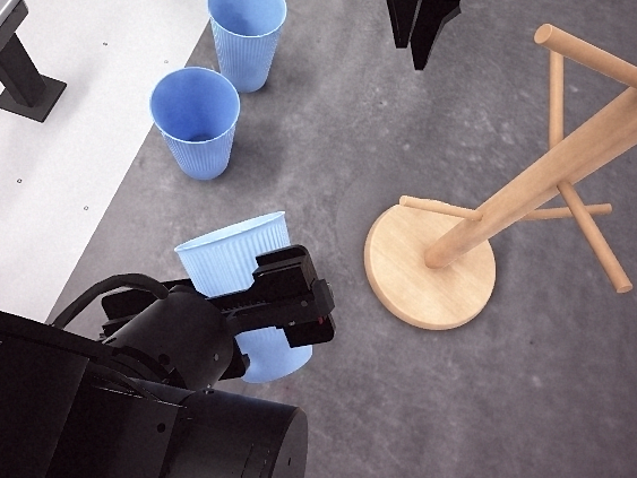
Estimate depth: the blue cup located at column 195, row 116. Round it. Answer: About 50 centimeters.
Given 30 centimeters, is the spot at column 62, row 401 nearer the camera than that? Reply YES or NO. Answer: YES.
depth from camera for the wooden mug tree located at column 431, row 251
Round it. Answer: About 50 centimeters.
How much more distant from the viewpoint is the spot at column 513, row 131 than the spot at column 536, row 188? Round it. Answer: About 30 centimeters.
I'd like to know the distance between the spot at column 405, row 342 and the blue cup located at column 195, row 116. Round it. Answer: About 34 centimeters.
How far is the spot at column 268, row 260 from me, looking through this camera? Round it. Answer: About 26 centimeters.
